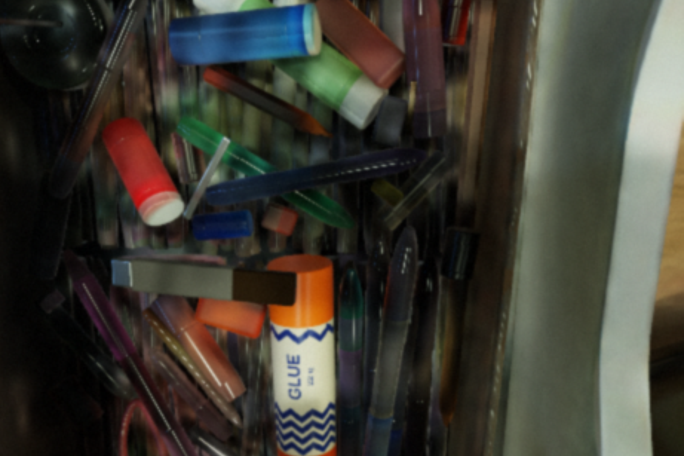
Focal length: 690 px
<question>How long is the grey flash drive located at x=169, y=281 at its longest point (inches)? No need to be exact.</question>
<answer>3 inches</answer>
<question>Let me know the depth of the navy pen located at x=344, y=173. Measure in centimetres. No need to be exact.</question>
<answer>24 centimetres</answer>
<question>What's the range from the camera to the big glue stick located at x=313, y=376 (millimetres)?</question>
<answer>274 millimetres</answer>
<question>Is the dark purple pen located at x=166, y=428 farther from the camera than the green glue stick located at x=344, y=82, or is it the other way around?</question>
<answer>the dark purple pen</answer>
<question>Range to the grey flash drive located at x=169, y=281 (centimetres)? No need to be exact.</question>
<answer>26 centimetres</answer>
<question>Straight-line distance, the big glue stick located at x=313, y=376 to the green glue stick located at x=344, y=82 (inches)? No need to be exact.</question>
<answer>4 inches</answer>
